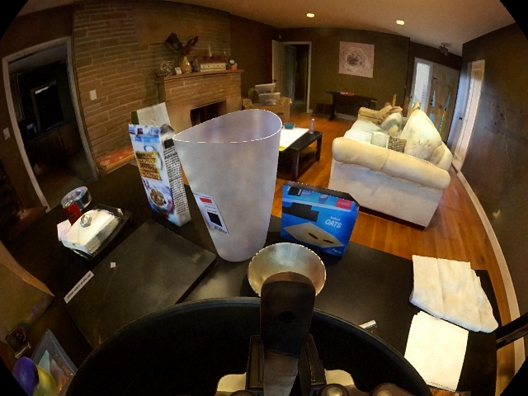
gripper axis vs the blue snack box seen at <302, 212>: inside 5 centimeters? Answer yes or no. no
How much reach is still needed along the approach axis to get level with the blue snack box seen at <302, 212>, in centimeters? about 42 centimeters
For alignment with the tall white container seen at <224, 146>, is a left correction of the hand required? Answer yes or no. yes
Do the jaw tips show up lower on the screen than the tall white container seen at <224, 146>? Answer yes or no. yes
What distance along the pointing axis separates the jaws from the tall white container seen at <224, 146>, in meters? about 0.22 meters
